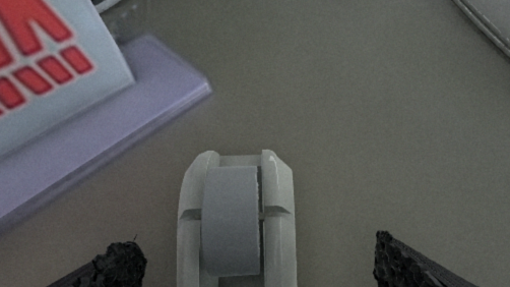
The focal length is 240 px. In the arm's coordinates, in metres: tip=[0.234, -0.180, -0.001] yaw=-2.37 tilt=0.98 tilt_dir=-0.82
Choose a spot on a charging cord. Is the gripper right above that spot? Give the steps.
Charging cord: at (467, 14)
Going straight down, the gripper lands at: (260, 258)
Offset right in the picture ≈ 0.212 m
Offset up in the picture ≈ 0.233 m
Picture right, in the arm's axes = (cos(yaw), sin(yaw)) = (cos(-2.37), sin(-2.37)) = (-0.717, -0.697)
Picture up, in the arm's axes = (-sin(yaw), cos(yaw)) = (0.697, -0.717)
Move = offset right × picture right + offset up × picture up = 0.212 × (-0.717, -0.697) + 0.233 × (0.697, -0.717) = (0.010, -0.315) m
Target = tip + move = (0.234, -0.180) + (0.010, -0.315) = (0.244, -0.495) m
Distance to move = √(0.010² + (-0.315)²) = 0.315 m
Lined up (within 0.02 m)? 0.315 ≥ 0.02, so no
